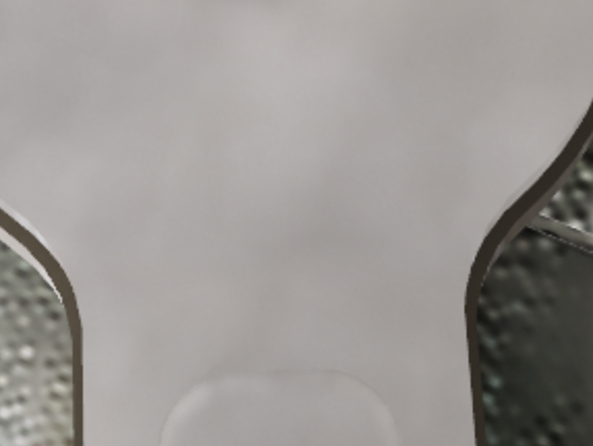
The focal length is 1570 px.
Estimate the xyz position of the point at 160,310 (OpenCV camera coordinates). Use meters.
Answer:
(-0.008, 0.005, 0.098)

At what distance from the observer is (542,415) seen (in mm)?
227

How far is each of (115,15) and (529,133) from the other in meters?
0.029

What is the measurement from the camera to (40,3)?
10.5 centimetres

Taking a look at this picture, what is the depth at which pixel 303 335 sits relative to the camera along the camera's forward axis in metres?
0.097

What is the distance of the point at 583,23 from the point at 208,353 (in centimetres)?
3.3

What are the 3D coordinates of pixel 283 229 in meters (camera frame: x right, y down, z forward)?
(-0.001, 0.000, 0.100)

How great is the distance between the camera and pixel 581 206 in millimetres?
233

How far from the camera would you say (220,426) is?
0.309 feet

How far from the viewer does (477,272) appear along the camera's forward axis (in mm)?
102

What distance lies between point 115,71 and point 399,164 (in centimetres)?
2.0

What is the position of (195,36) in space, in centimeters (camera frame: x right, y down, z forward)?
(-0.7, -1.2, 10.4)

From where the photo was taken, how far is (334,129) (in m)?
0.102

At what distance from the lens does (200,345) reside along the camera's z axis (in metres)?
0.097

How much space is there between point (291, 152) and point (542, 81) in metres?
0.017

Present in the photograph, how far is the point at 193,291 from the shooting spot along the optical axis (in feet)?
0.322
